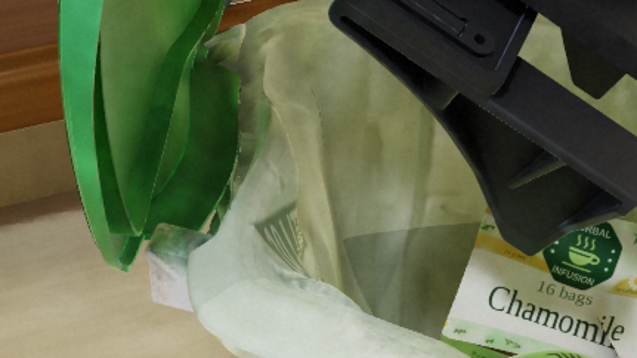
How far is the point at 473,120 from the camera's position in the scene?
0.406m

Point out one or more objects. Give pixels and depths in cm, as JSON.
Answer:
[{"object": "bin", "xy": [172, 163], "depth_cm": 47.6}]

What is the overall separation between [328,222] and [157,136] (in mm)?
127

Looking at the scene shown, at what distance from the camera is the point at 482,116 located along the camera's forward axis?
1.322 feet

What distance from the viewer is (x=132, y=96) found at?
17.69 inches

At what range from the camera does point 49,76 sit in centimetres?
73.8

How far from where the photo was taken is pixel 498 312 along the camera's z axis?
20.01 inches

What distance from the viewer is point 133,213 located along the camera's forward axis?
1.399 feet

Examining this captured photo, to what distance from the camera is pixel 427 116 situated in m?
0.595

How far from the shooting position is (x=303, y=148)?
55.8cm

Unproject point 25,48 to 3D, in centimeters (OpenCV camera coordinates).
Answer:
(-15.0, -6.8, 74.1)

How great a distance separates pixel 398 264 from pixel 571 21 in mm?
266

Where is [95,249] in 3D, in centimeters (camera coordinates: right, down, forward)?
(-13.3, 4.2, 85.3)
